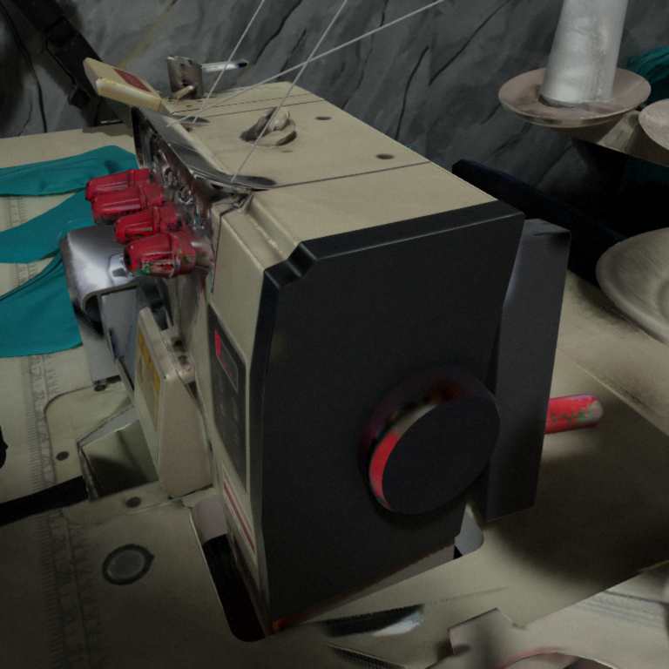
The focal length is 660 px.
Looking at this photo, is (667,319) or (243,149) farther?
(243,149)

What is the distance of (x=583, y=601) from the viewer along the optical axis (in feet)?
0.933

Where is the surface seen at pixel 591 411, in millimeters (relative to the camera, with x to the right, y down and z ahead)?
(180, 54, 464)

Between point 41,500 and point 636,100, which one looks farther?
point 636,100

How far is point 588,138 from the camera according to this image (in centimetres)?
47.7

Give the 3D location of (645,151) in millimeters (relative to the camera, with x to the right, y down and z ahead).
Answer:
(207, -122, 441)

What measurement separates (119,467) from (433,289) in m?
0.303

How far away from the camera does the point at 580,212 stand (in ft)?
2.134

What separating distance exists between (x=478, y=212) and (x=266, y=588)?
21.0 cm

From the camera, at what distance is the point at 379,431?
288mm

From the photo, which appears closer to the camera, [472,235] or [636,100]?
[472,235]

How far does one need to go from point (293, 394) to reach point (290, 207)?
7.8 centimetres

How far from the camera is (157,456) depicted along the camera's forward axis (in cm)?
39.6

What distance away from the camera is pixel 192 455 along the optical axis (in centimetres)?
40.5

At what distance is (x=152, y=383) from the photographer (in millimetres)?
393

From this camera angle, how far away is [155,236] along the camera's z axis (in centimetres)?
30.1

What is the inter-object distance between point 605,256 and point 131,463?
39.0 centimetres
